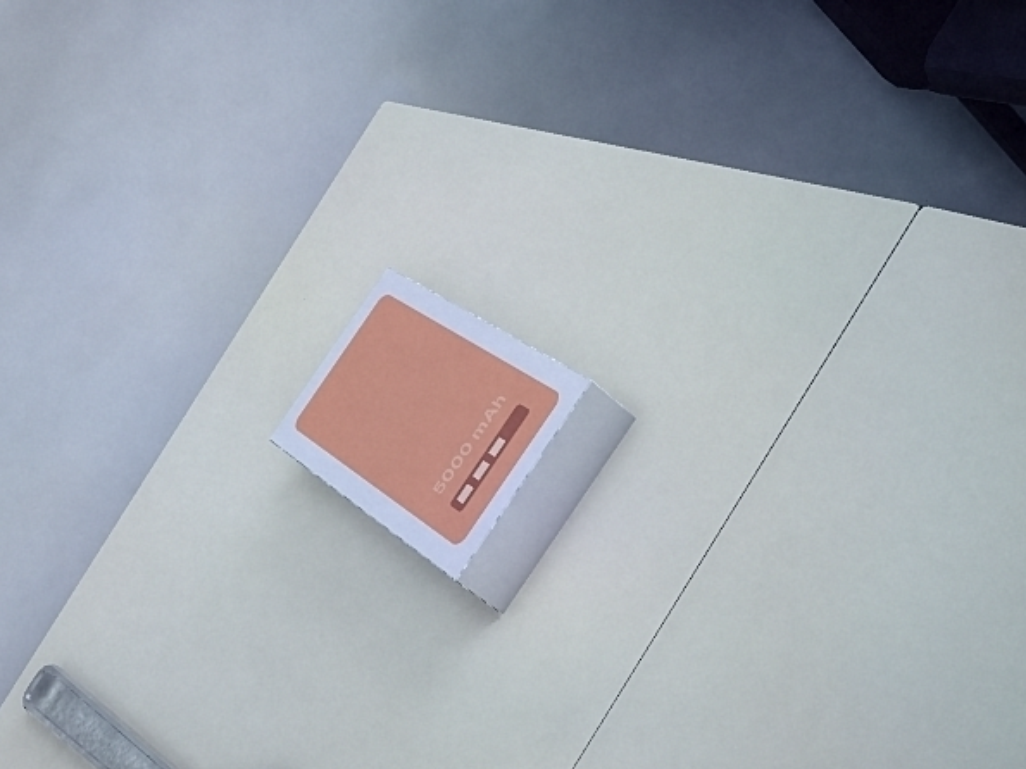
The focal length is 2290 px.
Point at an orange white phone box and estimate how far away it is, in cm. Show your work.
Position in the image: (445, 475)
Opposite edges: (385, 527), (516, 337)
Apparent span = sqrt((516 - 385)^2 + (527 - 337)^2) = 231 px
Actual span: about 10.0 cm
Depth = focal length * actual span / apparent span = 2290 * 10.0 / 231 = 99.1 cm
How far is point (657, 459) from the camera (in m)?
0.942
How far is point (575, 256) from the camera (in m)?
1.049
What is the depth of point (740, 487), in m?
0.901
